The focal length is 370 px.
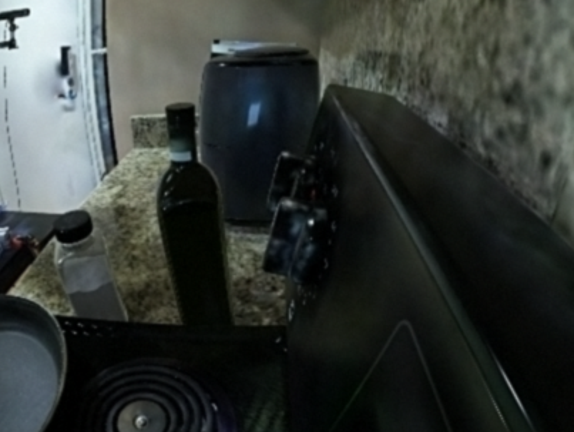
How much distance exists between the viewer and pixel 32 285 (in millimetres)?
559

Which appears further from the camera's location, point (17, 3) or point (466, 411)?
point (17, 3)

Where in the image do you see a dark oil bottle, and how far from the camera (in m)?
(184, 214), 0.381 m

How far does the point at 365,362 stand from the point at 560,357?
6.4 centimetres

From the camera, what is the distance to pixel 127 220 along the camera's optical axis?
0.76m

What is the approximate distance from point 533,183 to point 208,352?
1.242ft

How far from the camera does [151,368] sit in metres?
0.37

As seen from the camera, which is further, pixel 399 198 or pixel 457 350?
pixel 399 198

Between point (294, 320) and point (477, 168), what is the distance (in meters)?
0.14

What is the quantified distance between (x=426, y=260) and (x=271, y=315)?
466mm

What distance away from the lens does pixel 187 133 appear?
363 mm

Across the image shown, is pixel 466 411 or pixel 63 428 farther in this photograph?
pixel 63 428

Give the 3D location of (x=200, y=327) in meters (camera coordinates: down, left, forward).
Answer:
(0.134, 0.107, 0.432)

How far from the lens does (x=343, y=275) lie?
149 mm

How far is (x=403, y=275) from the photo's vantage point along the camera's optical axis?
99 millimetres

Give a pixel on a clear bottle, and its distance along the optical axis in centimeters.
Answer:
(89, 288), 44.8 centimeters

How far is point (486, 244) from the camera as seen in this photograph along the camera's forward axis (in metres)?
0.09

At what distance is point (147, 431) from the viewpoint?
30.3cm

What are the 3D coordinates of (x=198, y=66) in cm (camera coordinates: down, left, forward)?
(-44.5, 27.7, 104.8)
